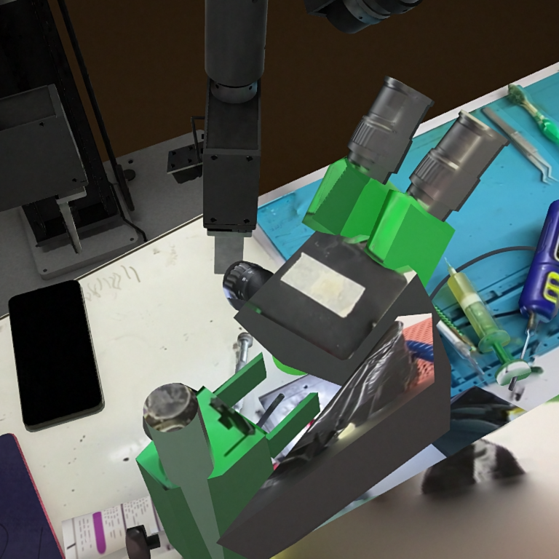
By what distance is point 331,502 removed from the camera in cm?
52.3

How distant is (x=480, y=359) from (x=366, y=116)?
0.318m

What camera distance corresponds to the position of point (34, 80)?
54.82 inches

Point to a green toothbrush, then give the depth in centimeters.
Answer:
(552, 123), 106.3 centimeters

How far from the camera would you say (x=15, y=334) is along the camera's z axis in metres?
0.955

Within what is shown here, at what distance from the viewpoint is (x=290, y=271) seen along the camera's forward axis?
0.674 m

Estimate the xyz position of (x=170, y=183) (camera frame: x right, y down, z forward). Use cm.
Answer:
(-19.0, -16.8, 169.0)

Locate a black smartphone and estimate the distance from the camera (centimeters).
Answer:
(55, 373), 91.9 centimeters

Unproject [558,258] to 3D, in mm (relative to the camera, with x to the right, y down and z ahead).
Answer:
(261, -20, 908)

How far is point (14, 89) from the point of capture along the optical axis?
1391 millimetres

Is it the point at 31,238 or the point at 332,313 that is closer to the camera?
the point at 332,313

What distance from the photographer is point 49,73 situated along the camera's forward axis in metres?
1.393

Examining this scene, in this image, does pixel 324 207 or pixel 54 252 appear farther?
pixel 54 252

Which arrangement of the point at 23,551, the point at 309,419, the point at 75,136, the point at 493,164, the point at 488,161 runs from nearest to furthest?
1. the point at 488,161
2. the point at 309,419
3. the point at 23,551
4. the point at 493,164
5. the point at 75,136

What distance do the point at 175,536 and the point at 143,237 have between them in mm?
942

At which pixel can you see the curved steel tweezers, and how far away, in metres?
[541,158], 1.040 metres

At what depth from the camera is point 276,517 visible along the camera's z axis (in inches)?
20.47

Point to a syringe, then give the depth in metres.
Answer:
(471,301), 0.908 metres

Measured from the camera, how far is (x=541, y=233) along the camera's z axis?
937mm

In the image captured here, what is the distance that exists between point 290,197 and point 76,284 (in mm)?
246

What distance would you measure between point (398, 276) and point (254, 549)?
8.10 inches
